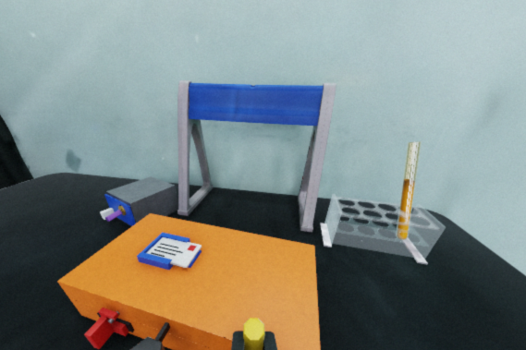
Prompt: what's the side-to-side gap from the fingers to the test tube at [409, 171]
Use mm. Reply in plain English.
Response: The horizontal offset in the image from the tool tip to the test tube at [409, 171] is 279 millimeters to the right.

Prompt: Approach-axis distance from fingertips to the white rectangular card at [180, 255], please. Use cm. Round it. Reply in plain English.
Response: Measured along the approach axis, the fingertips are short of the white rectangular card at [180, 255] by 10 centimeters.

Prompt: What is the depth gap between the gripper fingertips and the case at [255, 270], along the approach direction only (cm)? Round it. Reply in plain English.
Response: Depth-wise, along the approach, the case at [255, 270] lies in front of the fingers by 9 centimeters.

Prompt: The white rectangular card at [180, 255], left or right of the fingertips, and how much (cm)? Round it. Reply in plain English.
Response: Seen from the wrist camera, the white rectangular card at [180, 255] is offset from the fingertips by 9 centimeters to the left.

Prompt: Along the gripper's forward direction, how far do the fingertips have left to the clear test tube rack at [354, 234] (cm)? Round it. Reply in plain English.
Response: The approach-axis offset between the TCP and the clear test tube rack at [354, 234] is 20 centimeters.

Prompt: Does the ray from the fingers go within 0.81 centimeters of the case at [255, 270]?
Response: no

